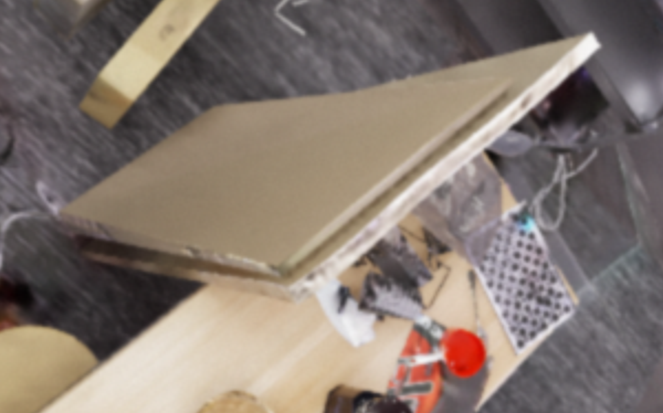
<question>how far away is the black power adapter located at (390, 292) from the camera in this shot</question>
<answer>1.65 m</answer>
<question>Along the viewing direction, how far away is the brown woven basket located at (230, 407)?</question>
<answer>1.50 m</answer>
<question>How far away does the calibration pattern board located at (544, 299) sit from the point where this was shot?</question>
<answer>1.89 m</answer>
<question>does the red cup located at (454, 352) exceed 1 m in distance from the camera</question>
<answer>yes</answer>
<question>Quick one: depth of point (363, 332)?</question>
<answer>1.67 m</answer>
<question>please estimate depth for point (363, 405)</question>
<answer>1.51 m</answer>
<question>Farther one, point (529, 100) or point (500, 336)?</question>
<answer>point (500, 336)</answer>
